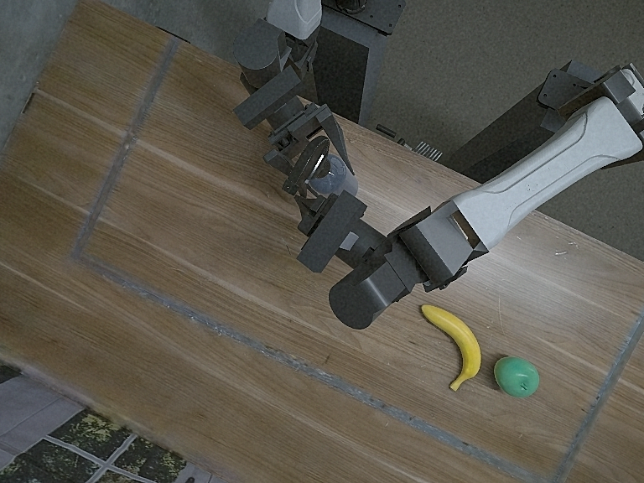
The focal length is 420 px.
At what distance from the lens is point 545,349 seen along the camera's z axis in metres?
0.80

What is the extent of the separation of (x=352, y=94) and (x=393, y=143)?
0.36 m

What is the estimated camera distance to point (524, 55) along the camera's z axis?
1661 mm

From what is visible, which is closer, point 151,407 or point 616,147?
point 616,147

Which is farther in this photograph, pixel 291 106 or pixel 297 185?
pixel 291 106

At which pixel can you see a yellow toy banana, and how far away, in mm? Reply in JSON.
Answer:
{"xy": [452, 322], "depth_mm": 780}

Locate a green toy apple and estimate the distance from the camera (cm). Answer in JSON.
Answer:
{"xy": [518, 385], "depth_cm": 73.4}

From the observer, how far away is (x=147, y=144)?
839 mm

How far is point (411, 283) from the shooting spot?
1.506 ft

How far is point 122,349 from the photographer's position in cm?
84.1

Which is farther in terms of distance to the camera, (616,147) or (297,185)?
(297,185)

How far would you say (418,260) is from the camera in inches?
18.09

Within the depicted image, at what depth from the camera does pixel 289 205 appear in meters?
0.83

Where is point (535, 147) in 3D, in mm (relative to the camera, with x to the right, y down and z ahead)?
(458, -203, 908)

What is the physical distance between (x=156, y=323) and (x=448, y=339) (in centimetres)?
57.2

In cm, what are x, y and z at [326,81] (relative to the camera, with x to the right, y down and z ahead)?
(1.2, -42.0, 111.2)

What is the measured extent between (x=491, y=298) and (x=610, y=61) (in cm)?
141.4

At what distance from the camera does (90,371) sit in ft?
2.77

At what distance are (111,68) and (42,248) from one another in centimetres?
38.6
